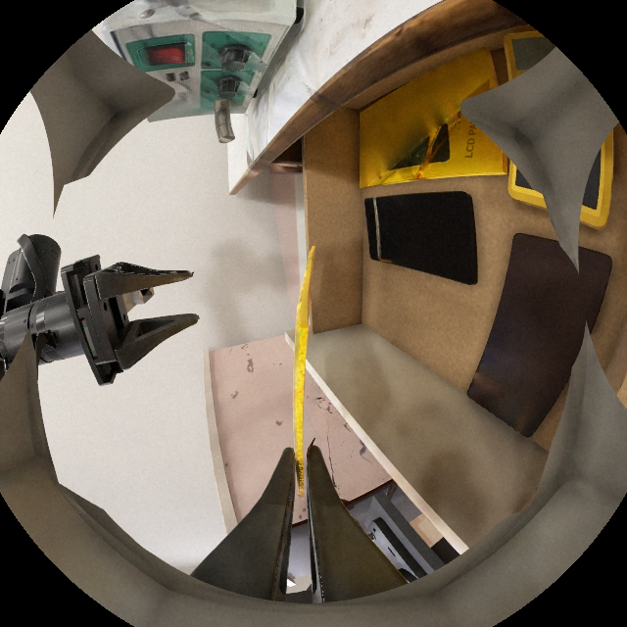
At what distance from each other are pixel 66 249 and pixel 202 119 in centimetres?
54.8

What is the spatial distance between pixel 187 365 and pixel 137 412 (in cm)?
29.8

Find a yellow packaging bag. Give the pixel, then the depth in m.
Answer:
[306,295], 0.085 m

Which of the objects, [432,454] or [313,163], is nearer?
[432,454]

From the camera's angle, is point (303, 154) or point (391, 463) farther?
point (303, 154)

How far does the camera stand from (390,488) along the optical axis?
1.075 ft

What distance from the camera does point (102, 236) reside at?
0.499 metres

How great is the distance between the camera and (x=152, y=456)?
30.16 inches

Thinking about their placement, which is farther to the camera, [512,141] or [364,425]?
[364,425]

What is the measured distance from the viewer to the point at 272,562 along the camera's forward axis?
0.033m

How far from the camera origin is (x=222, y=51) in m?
0.104

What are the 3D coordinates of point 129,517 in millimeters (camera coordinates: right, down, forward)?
(-1067, 1187, 804)

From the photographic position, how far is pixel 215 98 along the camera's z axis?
184 mm

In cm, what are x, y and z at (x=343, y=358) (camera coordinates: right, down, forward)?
(3.4, 5.1, 27.8)

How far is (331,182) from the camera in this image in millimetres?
275

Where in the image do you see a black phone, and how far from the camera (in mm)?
(396, 239), 247 mm

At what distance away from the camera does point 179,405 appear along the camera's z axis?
2.483 ft

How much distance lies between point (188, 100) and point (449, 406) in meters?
0.405

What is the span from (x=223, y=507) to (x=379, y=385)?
11.52 inches
